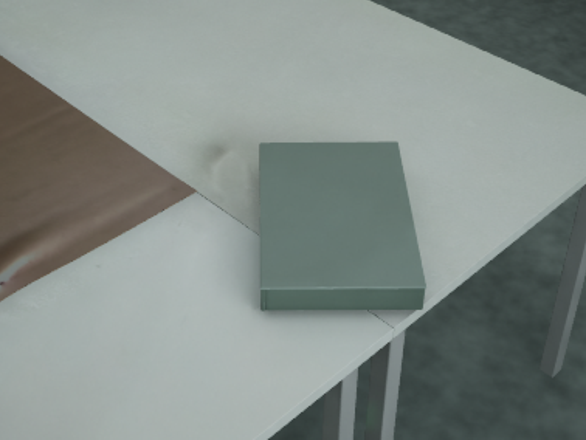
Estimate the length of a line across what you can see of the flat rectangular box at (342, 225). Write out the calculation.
Real size ≈ 25.9 cm
Opposite edges: (260, 226), (413, 225)
Apparent size = √((413 − 260)² + (226 − 225)²) = 153 px
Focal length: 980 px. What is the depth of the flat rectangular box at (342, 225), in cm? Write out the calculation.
Distance from the camera = focal length × real size / apparent size = 980 × 25.9 / 153 = 165.9 cm
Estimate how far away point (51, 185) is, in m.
1.853
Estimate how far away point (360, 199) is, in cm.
171.5
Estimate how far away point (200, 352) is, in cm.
151.3
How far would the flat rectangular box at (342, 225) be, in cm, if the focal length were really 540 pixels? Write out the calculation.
Distance from the camera = focal length × real size / apparent size = 540 × 25.9 / 153 = 91.4 cm
